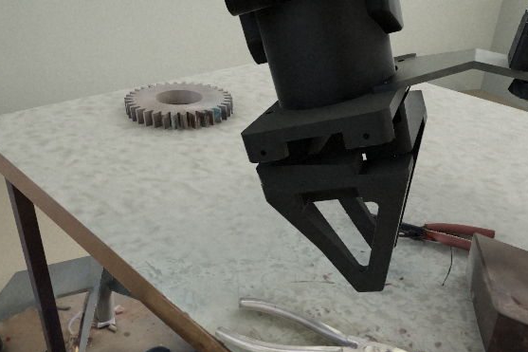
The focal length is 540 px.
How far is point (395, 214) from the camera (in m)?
0.238
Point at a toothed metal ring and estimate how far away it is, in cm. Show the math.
Location: (217, 106)
Endpoints: (125, 105), (233, 105)
Apparent span = 233 - 125 = 108 px
True span ≈ 13.4 cm
Depth = focal length * true span / apparent span = 540 * 13.4 / 108 = 67.0 cm
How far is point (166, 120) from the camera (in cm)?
64.5
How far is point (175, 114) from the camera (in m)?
0.641
